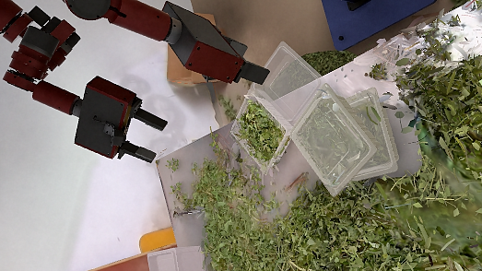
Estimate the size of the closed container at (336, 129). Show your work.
Real span ≈ 13.0 cm
Opposite edges: (307, 107), (358, 173)
Span in pixels = √((358 - 307)² + (173 - 107)²) = 83 px
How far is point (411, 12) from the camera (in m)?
1.400
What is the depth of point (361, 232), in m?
0.697
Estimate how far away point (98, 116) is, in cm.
85.0
